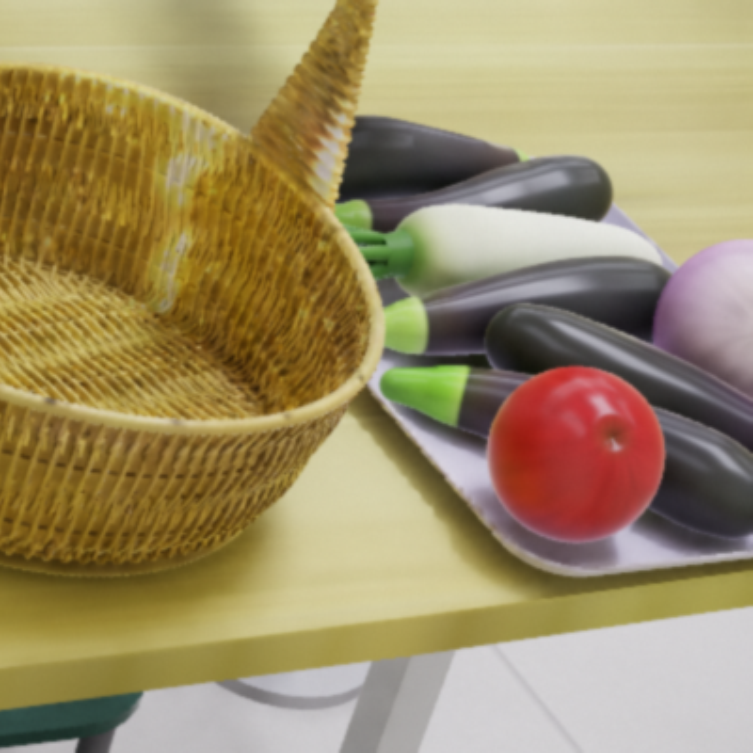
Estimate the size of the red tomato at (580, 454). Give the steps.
True span ≈ 6.9 cm
Endpoints: (488, 454), (664, 454)
Span in pixels = 664 - 488 = 176 px
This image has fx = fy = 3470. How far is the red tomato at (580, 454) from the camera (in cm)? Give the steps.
Distance from the camera = focal length · true span / span in pixels = 3470 · 6.9 / 176 = 136.0 cm
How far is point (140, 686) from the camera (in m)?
1.272
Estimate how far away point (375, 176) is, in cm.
154.9
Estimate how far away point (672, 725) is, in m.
2.628
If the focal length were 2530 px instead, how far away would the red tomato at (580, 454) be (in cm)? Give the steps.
Distance from the camera = focal length · true span / span in pixels = 2530 · 6.9 / 176 = 99.2 cm
